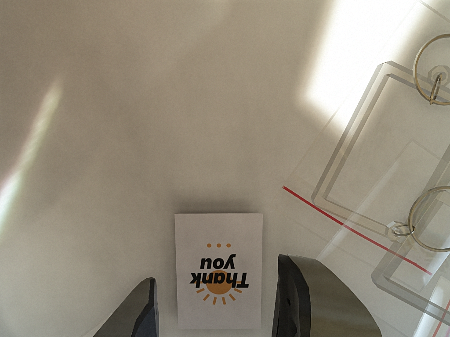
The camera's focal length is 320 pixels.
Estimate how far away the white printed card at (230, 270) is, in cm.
13.6
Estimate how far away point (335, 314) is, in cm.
7.7
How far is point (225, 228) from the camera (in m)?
0.13
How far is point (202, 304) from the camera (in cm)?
13.9
